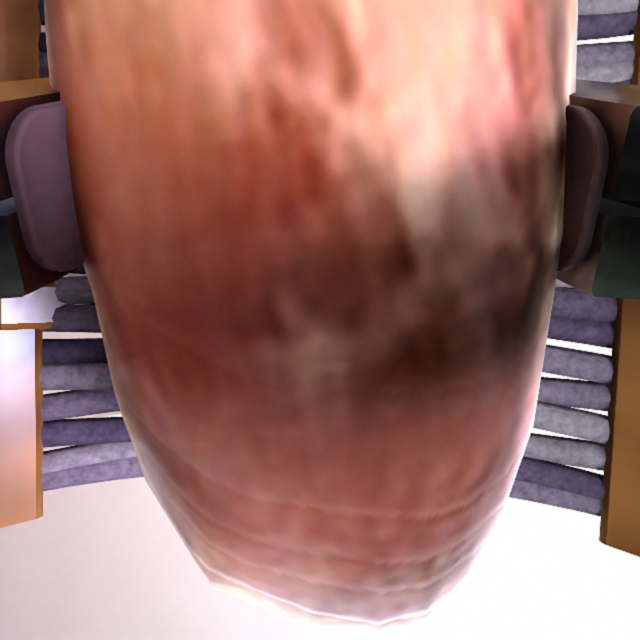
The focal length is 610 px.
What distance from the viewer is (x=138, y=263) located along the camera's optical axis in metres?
0.102

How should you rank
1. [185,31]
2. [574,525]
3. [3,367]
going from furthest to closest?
[574,525]
[3,367]
[185,31]

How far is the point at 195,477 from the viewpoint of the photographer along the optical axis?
0.107 m

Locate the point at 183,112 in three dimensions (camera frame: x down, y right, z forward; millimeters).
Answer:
(-32, -21, 95)

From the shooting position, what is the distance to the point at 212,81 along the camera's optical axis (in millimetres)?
93

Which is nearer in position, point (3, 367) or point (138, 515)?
point (3, 367)

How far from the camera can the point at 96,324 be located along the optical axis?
216 millimetres

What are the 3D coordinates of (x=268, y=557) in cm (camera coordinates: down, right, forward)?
(4.1, -0.9, 10.6)

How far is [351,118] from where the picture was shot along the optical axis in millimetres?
91

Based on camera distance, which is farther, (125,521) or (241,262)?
(125,521)

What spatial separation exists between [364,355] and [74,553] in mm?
495

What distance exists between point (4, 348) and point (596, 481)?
0.670ft

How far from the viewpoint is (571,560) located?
1.601 ft

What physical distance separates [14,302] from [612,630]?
0.512 m

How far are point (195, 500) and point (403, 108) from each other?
0.245ft

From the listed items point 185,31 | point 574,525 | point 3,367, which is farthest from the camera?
point 574,525

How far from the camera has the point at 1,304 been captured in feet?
0.653

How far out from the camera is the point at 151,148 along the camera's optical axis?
0.322 ft

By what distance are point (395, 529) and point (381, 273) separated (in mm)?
43

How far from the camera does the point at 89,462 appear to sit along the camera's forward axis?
0.220 meters

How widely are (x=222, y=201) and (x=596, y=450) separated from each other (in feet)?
0.557

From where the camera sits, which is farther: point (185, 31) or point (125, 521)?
point (125, 521)

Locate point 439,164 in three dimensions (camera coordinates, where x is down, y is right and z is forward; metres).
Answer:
(-0.024, 0.018, 0.092)
